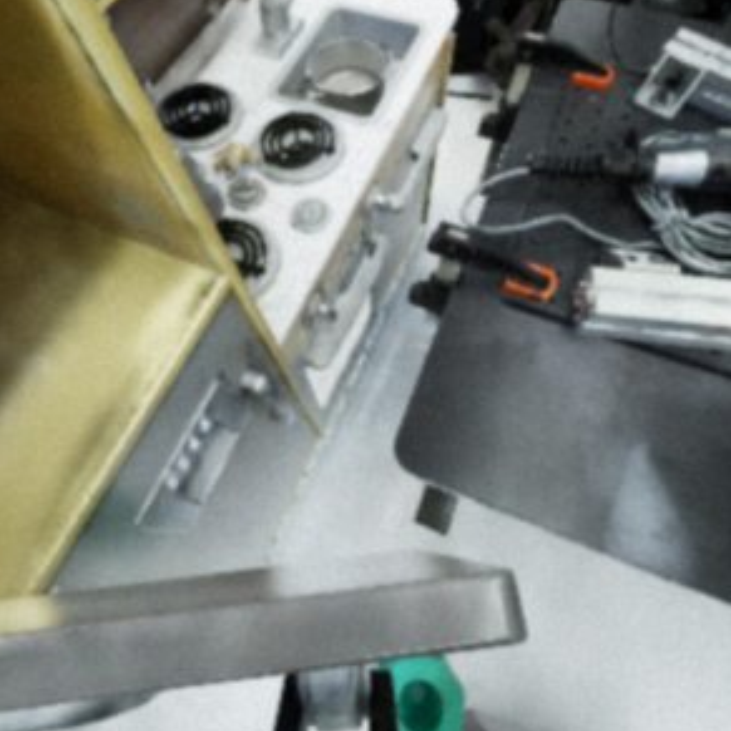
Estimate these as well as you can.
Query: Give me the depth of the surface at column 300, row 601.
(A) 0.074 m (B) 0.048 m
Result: A
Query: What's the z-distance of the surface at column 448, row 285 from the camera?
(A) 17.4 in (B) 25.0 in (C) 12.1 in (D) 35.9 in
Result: A
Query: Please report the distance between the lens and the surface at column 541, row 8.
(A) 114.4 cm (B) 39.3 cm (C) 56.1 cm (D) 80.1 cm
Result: A
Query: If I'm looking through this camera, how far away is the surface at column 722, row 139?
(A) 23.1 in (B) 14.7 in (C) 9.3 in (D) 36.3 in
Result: B
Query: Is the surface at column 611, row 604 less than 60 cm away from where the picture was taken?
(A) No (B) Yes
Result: A
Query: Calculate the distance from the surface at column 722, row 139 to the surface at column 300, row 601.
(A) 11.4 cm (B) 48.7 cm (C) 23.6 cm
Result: B
